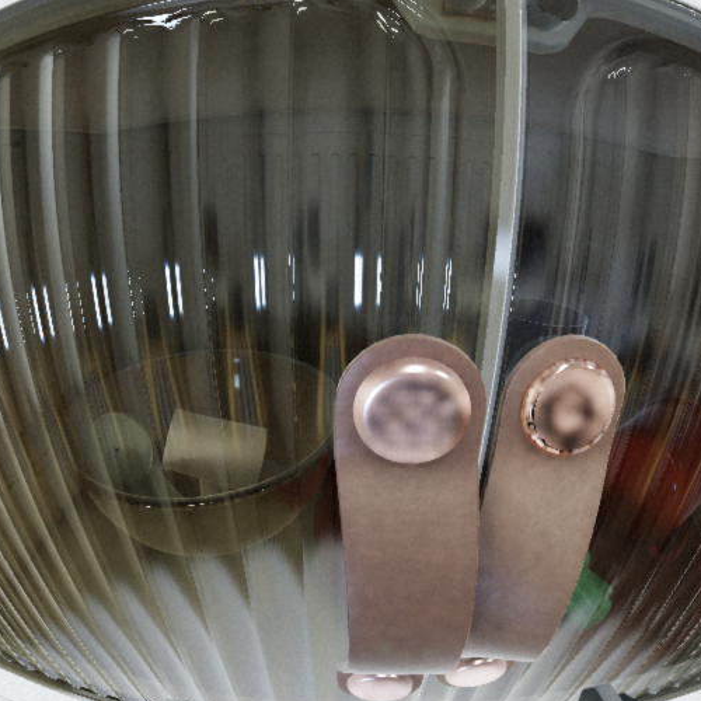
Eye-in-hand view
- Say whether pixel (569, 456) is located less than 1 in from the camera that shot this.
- no
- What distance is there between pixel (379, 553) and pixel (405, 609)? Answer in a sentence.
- I get 0.4 in.
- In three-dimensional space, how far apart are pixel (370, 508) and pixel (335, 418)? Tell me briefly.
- 0.5 in
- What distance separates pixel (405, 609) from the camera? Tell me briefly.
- About 2.4 in.
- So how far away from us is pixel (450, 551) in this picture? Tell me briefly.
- Depth: 2.4 in.
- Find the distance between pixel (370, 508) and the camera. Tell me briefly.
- 2.4 in or so.
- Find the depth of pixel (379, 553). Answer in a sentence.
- I'd estimate 2.4 in.
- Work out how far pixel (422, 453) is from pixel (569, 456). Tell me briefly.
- approx 1.0 in
